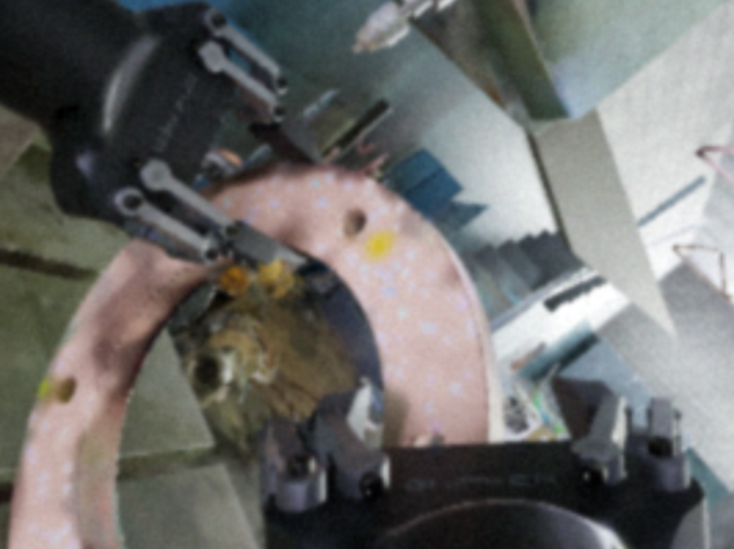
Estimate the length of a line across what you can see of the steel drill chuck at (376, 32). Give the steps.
Real size ≈ 11.9 cm
Endpoints: (353, 50), (409, 8)
Size in pixels = √((409 - 353)² + (50 - 8)²) = 70 px
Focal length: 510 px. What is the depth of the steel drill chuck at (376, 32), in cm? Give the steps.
Depth = focal length · real size / size in pixels = 510 · 11.9 / 70 = 86.7 cm
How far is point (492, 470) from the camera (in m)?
0.118
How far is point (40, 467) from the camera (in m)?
0.267
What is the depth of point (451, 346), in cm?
20.7
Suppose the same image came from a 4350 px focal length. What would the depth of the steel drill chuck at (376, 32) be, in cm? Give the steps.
Depth = focal length · real size / size in pixels = 4350 · 11.9 / 70 = 739.5 cm
